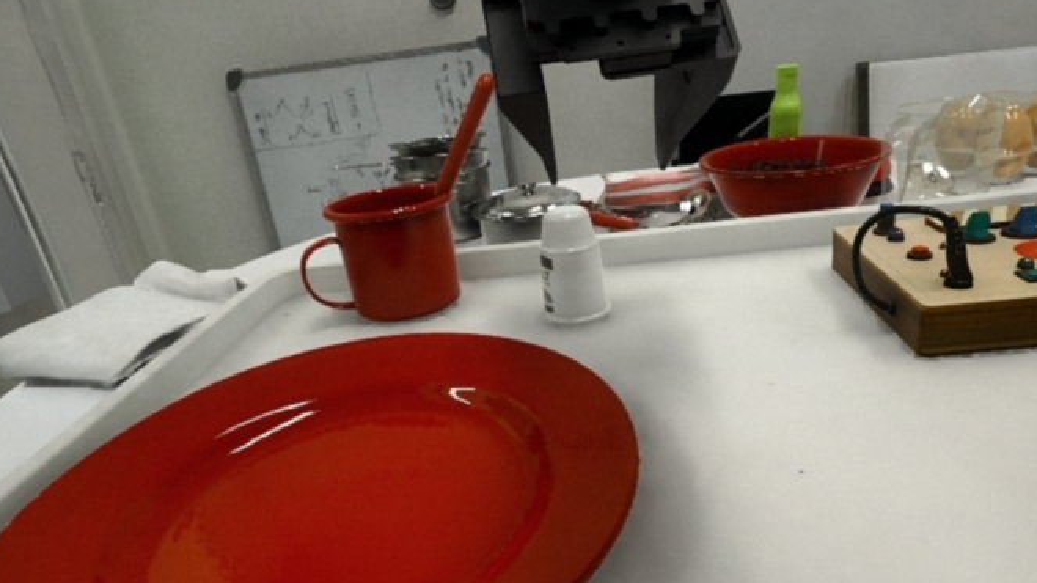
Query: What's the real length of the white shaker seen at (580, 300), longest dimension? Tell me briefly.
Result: Estimated 7.5 centimeters.
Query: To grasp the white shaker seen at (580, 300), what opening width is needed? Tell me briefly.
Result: Around 3.9 centimeters across.
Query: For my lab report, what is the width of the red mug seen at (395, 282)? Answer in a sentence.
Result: It's about 10.5 centimeters across.
